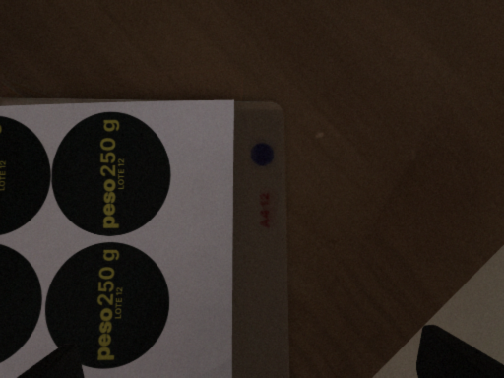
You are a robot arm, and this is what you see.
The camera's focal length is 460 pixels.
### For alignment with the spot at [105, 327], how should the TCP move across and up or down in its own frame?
left: 2.7 inches, then down: 2.9 inches

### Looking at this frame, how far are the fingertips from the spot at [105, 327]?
5.5 inches

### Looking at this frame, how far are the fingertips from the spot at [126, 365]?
5.4 inches

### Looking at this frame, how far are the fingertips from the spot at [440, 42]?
9.5 inches

